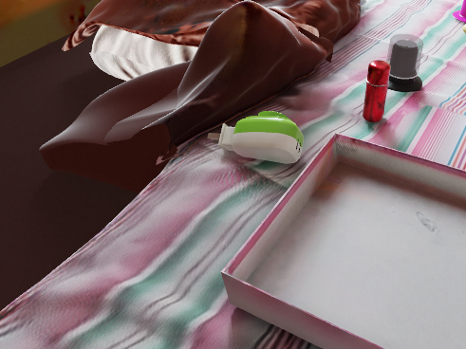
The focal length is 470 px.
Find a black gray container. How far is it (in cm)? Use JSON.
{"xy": [399, 54], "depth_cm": 57.9}
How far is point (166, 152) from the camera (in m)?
0.482
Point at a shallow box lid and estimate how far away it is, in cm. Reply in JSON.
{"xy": [407, 248], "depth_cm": 38.8}
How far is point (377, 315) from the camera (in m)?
0.336
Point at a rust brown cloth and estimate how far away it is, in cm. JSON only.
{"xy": [225, 72], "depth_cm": 50.8}
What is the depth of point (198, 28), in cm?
65.6
